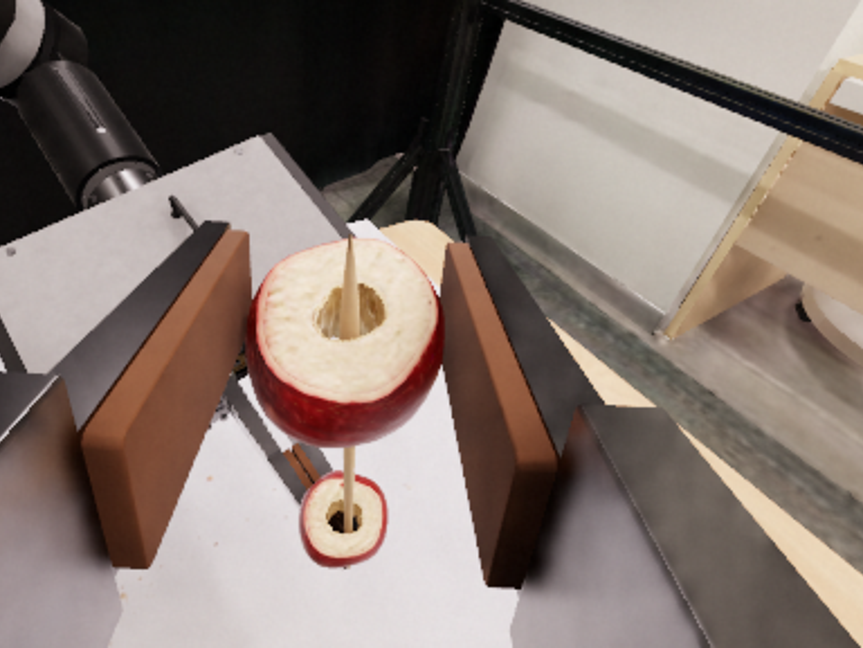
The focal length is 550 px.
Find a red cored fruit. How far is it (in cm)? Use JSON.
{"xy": [282, 363], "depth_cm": 7.2}
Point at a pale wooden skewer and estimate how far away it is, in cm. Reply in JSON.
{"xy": [351, 329], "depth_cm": 7.2}
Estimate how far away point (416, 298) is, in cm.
7.7
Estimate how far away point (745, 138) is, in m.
1.19
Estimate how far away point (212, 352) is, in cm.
6.3
